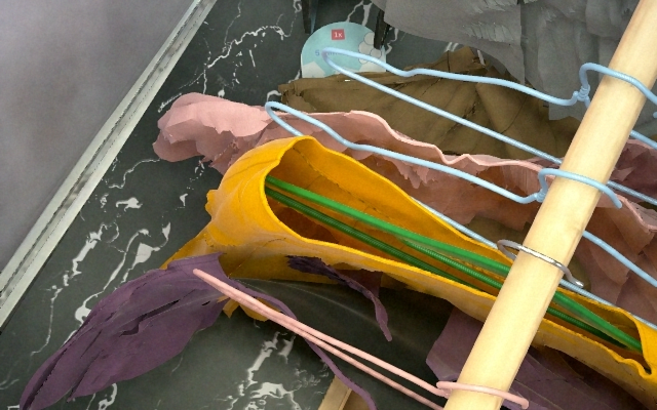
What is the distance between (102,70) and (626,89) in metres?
0.63

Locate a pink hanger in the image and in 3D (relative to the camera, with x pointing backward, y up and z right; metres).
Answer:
(280, 320), at (-1.101, -0.080, -0.033)

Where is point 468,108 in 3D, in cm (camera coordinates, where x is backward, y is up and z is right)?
(-140.0, 8.5, 12.3)

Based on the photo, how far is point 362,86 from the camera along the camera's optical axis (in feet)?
4.86

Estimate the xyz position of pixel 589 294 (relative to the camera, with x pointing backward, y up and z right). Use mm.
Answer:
(-1096, -62, 180)

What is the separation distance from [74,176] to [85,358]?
9.73 inches

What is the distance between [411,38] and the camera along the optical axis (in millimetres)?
1511

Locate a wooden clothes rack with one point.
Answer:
[492,367]

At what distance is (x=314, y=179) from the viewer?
1.10 meters

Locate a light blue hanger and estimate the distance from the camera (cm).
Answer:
[616,74], 90.0 cm

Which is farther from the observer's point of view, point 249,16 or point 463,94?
point 249,16

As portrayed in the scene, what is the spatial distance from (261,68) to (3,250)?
11.77 inches

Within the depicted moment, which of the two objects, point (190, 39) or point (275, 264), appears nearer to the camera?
point (275, 264)

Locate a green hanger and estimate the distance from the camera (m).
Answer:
(419, 240), 1.008 m

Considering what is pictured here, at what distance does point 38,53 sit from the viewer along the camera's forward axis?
4.042ft

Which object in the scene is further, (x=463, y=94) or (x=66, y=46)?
(x=463, y=94)

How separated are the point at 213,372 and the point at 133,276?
117mm

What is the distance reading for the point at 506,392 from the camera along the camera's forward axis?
873mm

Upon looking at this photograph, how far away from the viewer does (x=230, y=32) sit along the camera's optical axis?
4.987 ft

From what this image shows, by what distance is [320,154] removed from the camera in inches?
41.53

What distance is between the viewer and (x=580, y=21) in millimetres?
1169
